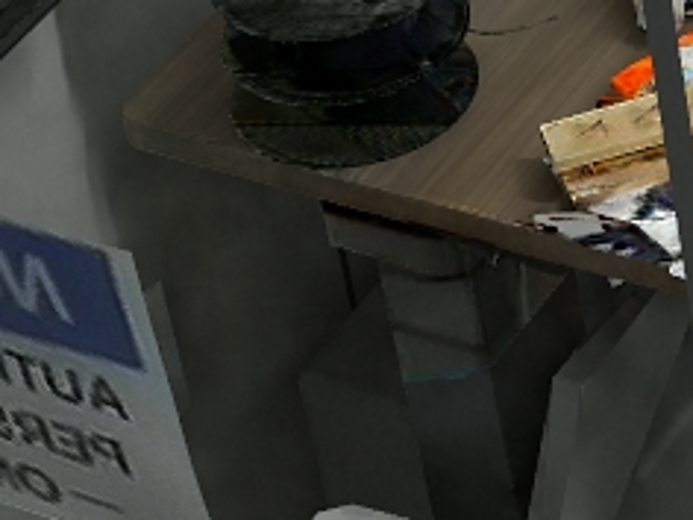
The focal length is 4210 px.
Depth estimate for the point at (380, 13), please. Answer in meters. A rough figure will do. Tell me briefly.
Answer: The point at (380, 13) is at a depth of 3.3 m.
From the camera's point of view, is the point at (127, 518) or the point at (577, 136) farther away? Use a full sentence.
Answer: Out of the point at (577, 136) and the point at (127, 518), the one further from the camera is the point at (577, 136).
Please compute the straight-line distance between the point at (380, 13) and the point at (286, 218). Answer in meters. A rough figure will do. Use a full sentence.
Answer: The point at (286, 218) lies at a distance from the point at (380, 13) of about 0.5 m.
